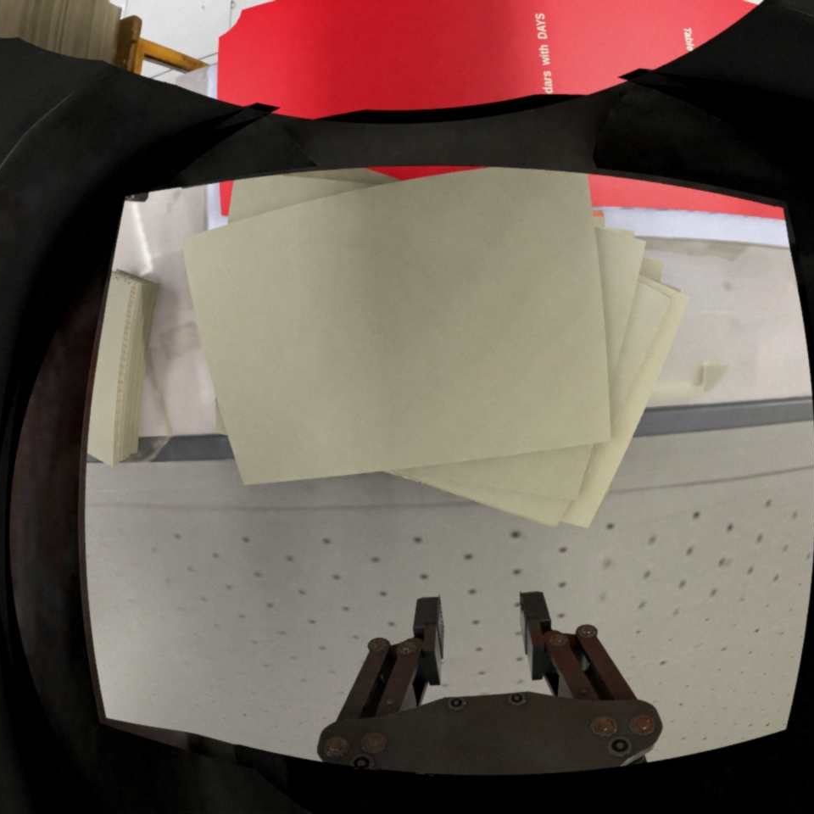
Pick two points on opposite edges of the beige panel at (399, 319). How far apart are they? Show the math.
Actual size ≈ 15.8 cm
Edges: (381, 184), (419, 466)
Size in the image = √((419 − 381)² + (466 − 184)²) = 285 px
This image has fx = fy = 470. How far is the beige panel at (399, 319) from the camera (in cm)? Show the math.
Depth = focal length × actual size ÷ size in the image = 470 × 15.8 ÷ 285 = 26.1 cm
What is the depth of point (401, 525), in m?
0.369
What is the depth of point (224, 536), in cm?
37.9
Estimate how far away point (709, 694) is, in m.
0.453
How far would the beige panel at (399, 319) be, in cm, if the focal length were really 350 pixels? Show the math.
Depth = focal length × actual size ÷ size in the image = 350 × 15.8 ÷ 285 = 19.4 cm
